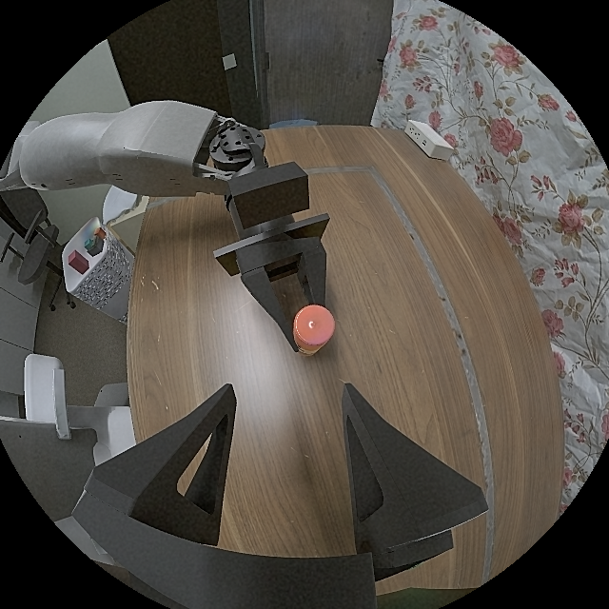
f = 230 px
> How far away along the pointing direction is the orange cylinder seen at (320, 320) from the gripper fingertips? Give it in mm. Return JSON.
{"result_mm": 53}
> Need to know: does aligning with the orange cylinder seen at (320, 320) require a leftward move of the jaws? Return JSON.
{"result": false}
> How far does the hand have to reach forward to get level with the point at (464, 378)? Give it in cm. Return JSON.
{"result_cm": 11}
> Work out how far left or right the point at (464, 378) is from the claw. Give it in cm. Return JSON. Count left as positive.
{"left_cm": -23}
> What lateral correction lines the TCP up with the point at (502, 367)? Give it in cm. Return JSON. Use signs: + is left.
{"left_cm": -32}
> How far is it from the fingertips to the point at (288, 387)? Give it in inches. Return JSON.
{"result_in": 6}
